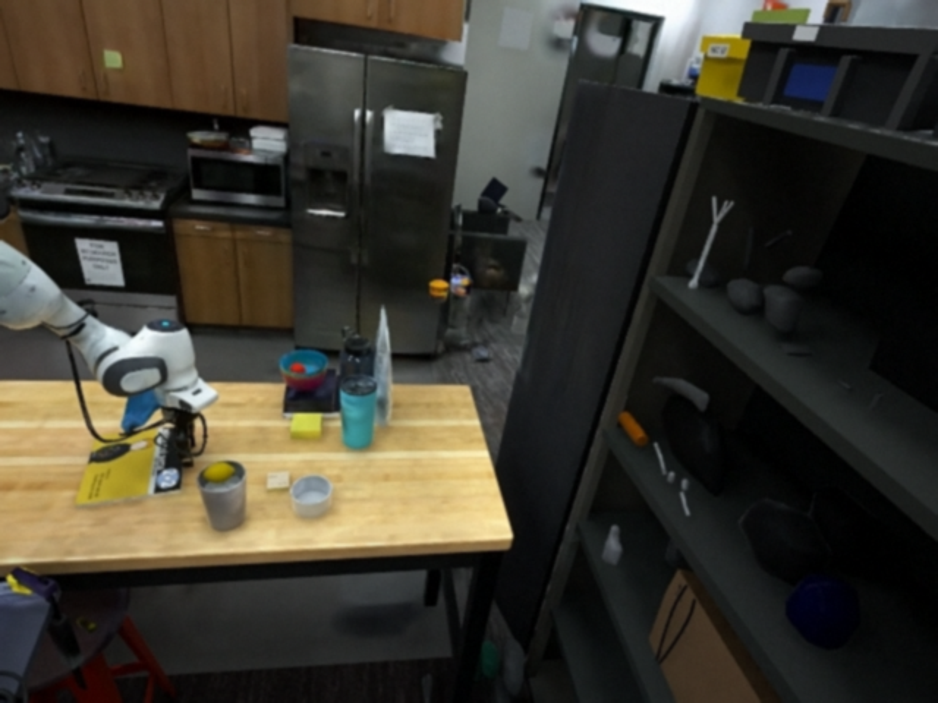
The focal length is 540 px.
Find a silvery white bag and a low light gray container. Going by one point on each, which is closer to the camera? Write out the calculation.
Silvery white bag: at (383, 384), depth ≈ 137.9 cm
Low light gray container: at (307, 497), depth ≈ 119.9 cm
Comparison: 119.9 < 137.9
Closer: low light gray container
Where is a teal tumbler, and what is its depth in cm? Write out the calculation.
Location: (356, 426)
Edges: (358, 374), (358, 449)
Apparent size = 449 - 374 = 75 px
Physical size ≈ 18.8 cm
Distance from the camera = focal length · physical size / apparent size = 540 · 18.8 / 75 = 135.4 cm
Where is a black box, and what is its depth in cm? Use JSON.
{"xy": [309, 399], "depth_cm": 142.4}
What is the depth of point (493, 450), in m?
3.028
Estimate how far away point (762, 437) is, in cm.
143.4
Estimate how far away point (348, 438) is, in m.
1.342
